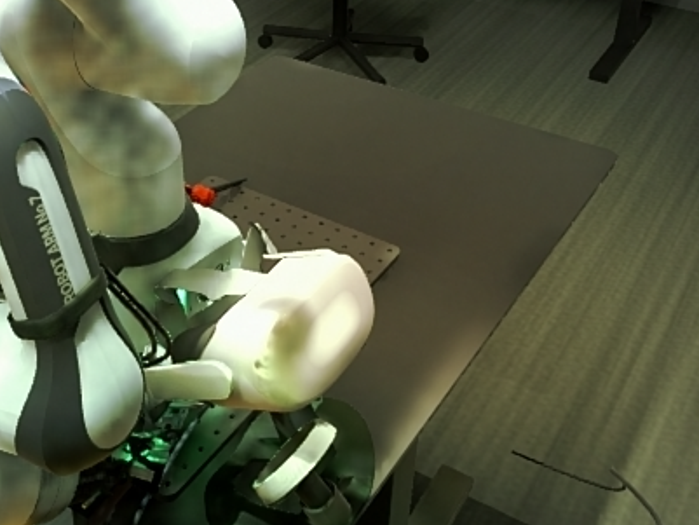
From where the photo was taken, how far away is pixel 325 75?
158.0 cm

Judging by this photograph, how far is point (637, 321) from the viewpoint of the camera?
240.8 cm

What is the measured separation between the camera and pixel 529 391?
220.4cm

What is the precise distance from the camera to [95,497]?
0.843 metres

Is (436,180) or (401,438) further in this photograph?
(436,180)

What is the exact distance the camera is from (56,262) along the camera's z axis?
0.545 meters

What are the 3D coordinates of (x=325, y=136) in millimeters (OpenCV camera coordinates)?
(-37, -190, 1425)

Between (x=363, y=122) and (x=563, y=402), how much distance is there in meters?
1.007

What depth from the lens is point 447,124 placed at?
146.7 centimetres

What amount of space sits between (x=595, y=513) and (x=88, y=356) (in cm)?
158.5

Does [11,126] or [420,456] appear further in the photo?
[420,456]

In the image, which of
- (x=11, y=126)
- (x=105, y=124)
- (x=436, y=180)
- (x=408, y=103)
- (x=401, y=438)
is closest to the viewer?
(x=11, y=126)

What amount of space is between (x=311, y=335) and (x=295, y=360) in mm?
26

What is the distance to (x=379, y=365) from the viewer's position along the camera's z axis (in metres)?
1.051

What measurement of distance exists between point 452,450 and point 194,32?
4.838 feet

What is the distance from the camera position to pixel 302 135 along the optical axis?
1.427 metres

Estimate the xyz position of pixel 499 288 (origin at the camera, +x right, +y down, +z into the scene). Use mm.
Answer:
(181, 31, 1163)
